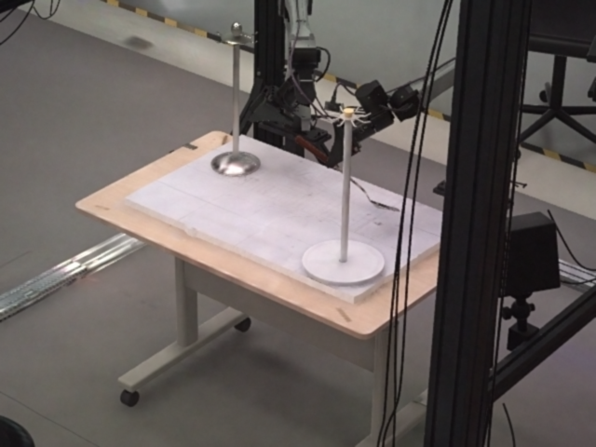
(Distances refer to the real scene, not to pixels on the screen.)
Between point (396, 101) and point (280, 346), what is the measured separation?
1065mm

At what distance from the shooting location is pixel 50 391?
4.72 m

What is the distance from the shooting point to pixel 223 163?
14.930 ft

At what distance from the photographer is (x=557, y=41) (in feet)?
19.05

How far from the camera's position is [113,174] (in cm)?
588.6

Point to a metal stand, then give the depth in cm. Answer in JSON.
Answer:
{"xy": [237, 161], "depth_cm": 455.0}

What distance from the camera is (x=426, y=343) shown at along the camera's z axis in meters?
4.98

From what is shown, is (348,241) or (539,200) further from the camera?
(539,200)

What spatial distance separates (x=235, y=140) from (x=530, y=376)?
1148 mm

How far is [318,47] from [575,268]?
55.17 inches

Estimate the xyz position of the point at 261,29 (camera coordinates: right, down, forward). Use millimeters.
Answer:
(-129, -681, 5694)

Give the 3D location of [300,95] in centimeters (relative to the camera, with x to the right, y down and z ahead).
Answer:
(0.6, -34.4, 435.8)

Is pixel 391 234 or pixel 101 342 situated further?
pixel 101 342

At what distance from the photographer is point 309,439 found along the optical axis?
454.6 centimetres

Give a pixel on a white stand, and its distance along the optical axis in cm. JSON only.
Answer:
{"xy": [359, 264], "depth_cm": 409.8}

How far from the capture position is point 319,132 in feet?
15.34

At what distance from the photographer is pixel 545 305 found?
5176mm

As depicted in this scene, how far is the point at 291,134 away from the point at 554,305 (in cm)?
109.4

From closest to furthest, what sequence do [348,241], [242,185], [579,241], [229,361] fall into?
[348,241], [242,185], [229,361], [579,241]
